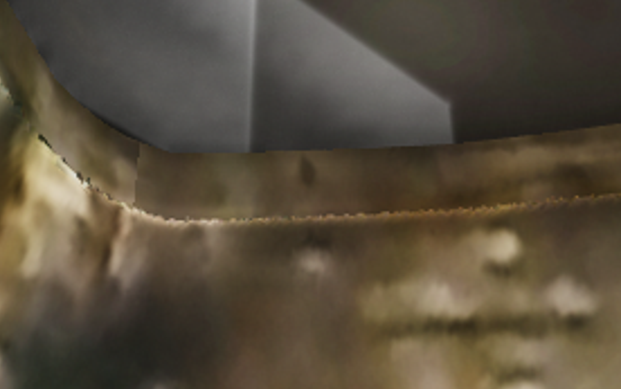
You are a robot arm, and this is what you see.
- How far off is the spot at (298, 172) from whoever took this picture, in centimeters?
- 24.9cm.
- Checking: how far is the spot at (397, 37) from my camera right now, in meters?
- 0.229m.
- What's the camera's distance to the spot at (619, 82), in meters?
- 0.238m.
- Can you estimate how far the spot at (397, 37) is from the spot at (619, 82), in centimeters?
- 4.6cm.
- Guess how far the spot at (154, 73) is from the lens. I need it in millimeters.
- 235mm.
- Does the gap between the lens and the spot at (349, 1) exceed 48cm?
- No.
